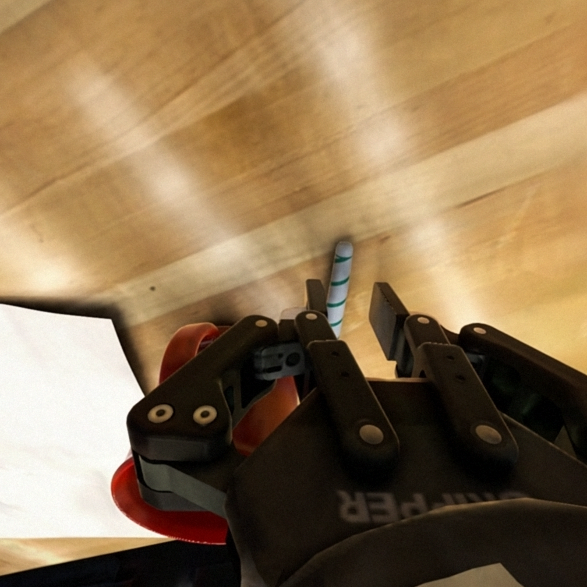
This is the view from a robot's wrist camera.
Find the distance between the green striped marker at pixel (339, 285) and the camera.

17.3 cm.

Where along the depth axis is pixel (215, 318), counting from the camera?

19.6 cm.

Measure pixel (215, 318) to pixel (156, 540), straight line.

31.0 cm.

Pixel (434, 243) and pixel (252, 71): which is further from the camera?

Pixel (434, 243).

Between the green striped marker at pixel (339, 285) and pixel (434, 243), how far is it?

5.2 cm.

